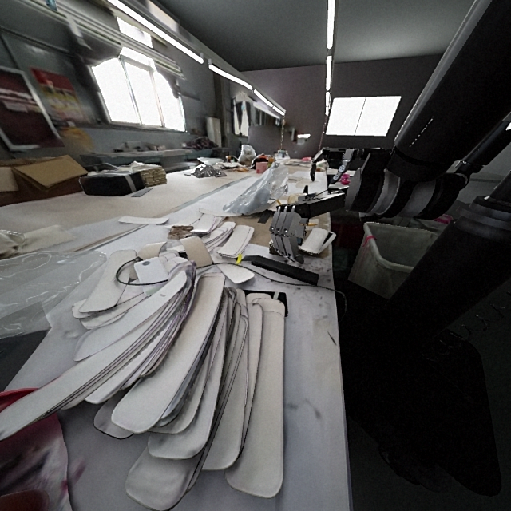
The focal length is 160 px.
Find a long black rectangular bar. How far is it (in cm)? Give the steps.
Location: (300, 271)
Opposite edges: (244, 256), (304, 272)
Size in the image = √((304 − 244)² + (272 − 256)²) = 62 px
True size ≈ 22.4 cm
Distance from the camera = focal length × true size ÷ size in the image = 160 × 22.4 ÷ 62 = 57.8 cm
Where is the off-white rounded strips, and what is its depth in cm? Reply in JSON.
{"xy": [156, 392], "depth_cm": 22.0}
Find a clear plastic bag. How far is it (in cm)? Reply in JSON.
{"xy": [50, 272], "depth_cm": 50.7}
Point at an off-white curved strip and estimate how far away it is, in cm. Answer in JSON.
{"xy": [108, 292], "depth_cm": 43.2}
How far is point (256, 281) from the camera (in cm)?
51.4
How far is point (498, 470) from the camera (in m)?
0.430
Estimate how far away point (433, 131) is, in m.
0.179
